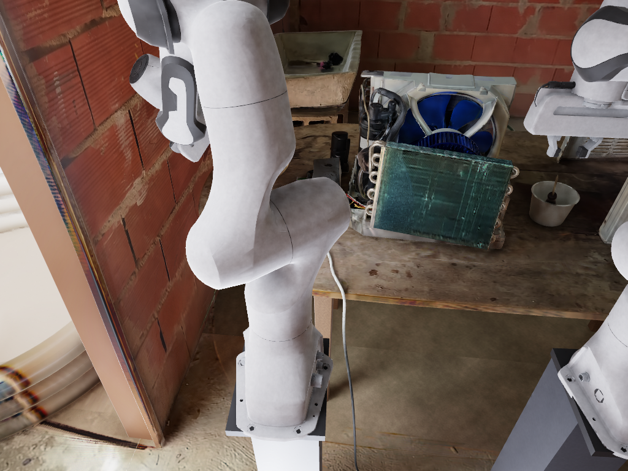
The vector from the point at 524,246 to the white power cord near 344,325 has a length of 51 cm.
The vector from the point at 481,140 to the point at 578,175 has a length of 41 cm.
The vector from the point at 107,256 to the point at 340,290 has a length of 60 cm.
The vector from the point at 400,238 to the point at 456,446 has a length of 85 cm.
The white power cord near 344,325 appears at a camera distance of 105 cm.
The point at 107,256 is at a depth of 114 cm.
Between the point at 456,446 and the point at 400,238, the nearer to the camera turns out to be the point at 400,238.
